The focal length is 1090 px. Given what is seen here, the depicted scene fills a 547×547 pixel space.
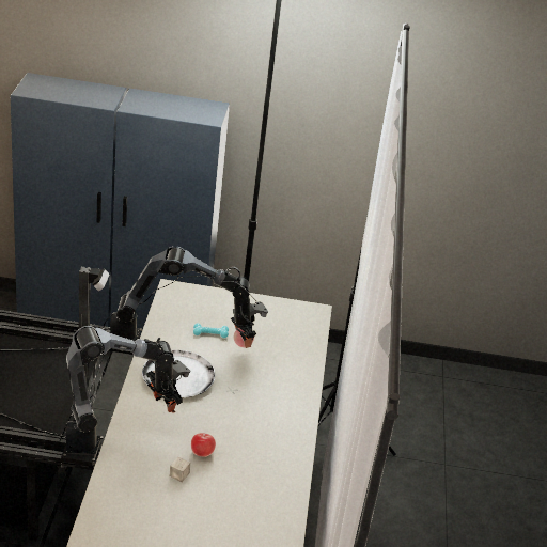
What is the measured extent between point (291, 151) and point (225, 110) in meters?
0.363

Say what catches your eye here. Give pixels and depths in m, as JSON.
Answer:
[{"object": "red toy apple", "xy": [201, 440], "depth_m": 3.522}, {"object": "plain wooden cube", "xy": [178, 466], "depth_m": 3.454}, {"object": "turquoise toy bone", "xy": [198, 326], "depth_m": 4.088}]

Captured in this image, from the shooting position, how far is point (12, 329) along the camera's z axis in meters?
3.986

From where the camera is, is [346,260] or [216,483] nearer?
[216,483]

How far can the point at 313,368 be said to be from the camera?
13.138 ft

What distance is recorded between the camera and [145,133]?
4.565 meters

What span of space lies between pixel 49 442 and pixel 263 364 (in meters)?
0.844

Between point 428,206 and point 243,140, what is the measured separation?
88.2 cm

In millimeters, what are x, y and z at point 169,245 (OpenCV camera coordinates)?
(-464, -126, 4868)

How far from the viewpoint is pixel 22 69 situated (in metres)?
4.740

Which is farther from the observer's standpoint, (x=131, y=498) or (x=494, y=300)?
(x=494, y=300)

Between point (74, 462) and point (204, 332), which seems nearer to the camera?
point (74, 462)

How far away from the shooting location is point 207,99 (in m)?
4.702

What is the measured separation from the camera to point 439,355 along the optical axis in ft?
17.497

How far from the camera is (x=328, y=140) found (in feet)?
15.627

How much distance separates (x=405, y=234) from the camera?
4986 mm

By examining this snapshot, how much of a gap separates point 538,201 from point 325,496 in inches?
68.55

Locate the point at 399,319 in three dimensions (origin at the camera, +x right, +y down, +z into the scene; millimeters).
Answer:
(257, 95, 2238)
